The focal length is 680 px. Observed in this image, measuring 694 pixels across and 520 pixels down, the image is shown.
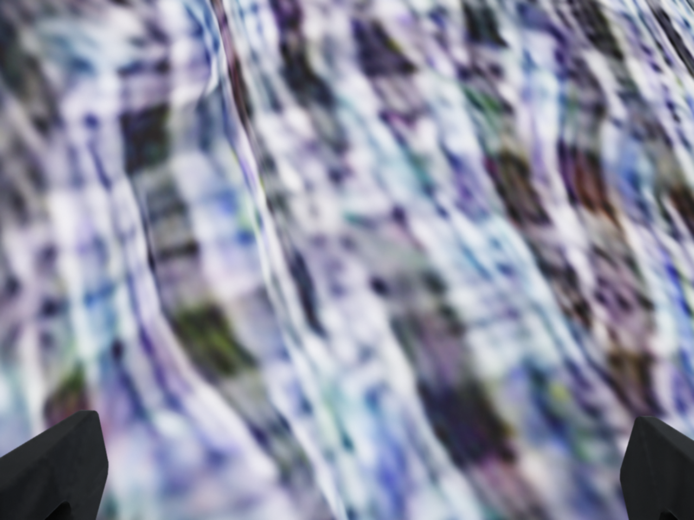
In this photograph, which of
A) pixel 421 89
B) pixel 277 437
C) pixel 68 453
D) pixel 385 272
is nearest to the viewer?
pixel 68 453

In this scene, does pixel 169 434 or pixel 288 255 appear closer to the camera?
pixel 169 434

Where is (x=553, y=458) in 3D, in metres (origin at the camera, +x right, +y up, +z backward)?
(0.050, -0.048, -0.163)

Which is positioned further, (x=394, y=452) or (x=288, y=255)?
(x=288, y=255)

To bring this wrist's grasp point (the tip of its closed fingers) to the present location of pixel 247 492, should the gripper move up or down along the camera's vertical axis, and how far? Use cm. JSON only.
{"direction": "down", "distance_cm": 2.4}

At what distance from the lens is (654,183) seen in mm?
189

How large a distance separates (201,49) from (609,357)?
0.145 metres

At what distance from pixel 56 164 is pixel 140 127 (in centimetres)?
2.5

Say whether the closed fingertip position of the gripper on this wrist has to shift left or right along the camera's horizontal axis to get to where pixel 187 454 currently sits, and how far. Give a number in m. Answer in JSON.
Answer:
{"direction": "left", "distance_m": 0.041}

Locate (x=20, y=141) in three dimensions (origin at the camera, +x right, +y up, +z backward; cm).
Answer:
(-9.4, 3.4, -19.4)

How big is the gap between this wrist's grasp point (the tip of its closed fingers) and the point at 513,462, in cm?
6.4

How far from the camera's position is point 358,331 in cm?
17.6

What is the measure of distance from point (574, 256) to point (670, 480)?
92 millimetres

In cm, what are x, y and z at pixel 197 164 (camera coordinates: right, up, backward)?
(-4.2, 2.7, -19.1)

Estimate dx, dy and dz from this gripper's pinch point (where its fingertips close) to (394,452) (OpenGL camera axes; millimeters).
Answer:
(9, -16, -49)

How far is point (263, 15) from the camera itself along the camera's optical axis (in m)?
0.217

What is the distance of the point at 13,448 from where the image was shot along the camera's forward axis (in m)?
0.163

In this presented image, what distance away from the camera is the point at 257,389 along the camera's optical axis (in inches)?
6.62

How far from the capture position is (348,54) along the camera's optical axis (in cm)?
21.2

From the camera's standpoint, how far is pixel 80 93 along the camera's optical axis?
19.9cm

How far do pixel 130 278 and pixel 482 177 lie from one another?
100mm

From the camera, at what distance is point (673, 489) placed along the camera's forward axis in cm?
9.7

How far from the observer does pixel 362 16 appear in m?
0.216

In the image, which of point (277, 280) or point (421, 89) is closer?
point (277, 280)

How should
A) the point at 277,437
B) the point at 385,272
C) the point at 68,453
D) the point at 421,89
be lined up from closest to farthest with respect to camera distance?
the point at 68,453, the point at 277,437, the point at 385,272, the point at 421,89

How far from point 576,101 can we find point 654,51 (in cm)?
2.7
